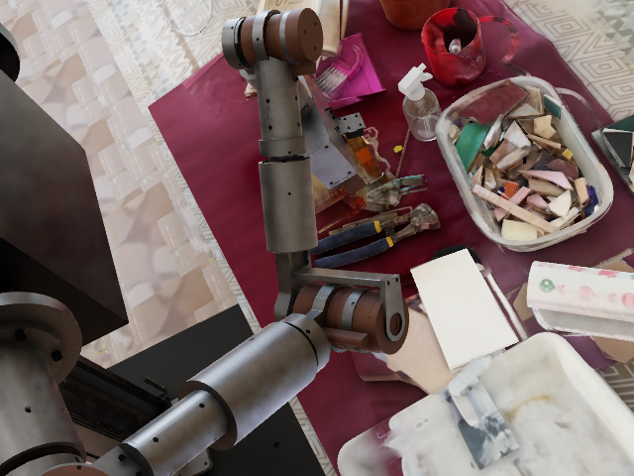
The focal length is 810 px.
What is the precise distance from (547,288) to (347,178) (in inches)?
12.73

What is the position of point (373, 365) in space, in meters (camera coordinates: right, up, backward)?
(0.082, -0.183, -1.170)

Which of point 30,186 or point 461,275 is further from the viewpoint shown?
point 461,275

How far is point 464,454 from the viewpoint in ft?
3.660

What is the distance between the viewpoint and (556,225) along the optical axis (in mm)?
1179

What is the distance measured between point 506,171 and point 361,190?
23.5cm

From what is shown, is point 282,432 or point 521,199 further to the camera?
point 282,432

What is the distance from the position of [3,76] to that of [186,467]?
95.9 cm

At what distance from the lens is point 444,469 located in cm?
111.5

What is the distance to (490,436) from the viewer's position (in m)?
1.110

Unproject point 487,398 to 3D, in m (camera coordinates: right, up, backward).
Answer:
(0.235, -0.220, -1.121)

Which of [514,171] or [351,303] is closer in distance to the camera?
[351,303]

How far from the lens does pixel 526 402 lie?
1.120 metres

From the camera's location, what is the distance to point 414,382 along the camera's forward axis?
115.9 centimetres

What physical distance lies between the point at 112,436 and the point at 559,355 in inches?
30.08

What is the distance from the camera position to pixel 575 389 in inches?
43.31

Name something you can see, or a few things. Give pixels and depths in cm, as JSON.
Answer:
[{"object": "translucent plastic tub", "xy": [450, 114], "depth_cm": 129.7}, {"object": "off-white card sheets", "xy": [469, 337], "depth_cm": 113.9}, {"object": "pink dustpan", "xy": [368, 82], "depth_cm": 144.2}, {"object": "printed paper towel roll", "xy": [543, 291], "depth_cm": 111.8}, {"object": "red cup", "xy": [442, 35], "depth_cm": 138.9}]

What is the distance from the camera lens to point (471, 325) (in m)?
1.145
